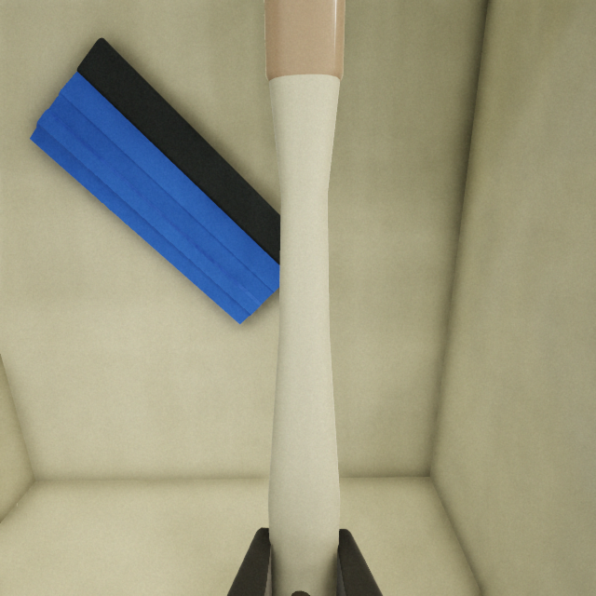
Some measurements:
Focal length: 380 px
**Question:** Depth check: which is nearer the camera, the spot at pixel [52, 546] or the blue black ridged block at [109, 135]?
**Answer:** the blue black ridged block at [109, 135]

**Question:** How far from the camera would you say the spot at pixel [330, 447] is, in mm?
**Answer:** roughly 70 mm

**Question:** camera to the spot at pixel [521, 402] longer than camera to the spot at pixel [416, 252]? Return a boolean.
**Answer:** false

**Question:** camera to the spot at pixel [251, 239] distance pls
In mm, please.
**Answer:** roughly 142 mm

